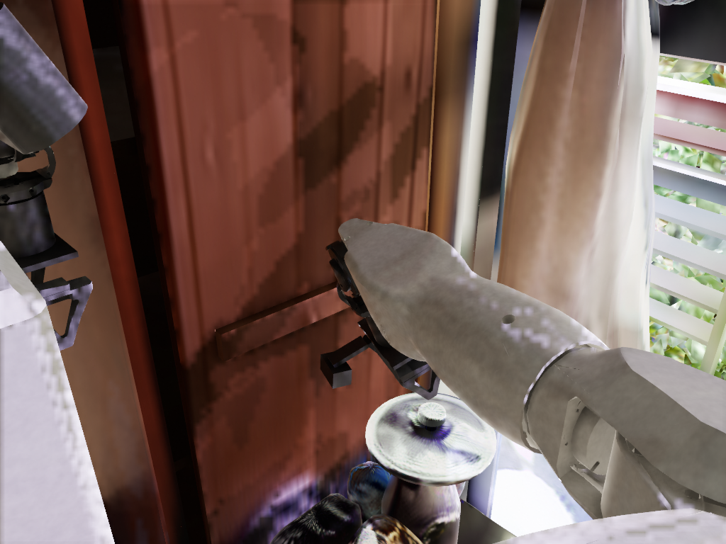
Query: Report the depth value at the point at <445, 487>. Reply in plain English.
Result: That's 923 mm.
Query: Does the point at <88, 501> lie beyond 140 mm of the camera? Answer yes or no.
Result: Yes.
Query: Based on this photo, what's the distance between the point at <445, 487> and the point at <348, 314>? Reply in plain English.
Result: Around 284 mm, point to point.
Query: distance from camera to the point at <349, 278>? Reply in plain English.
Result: Around 698 mm.
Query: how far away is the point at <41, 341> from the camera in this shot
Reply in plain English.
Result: About 259 mm.
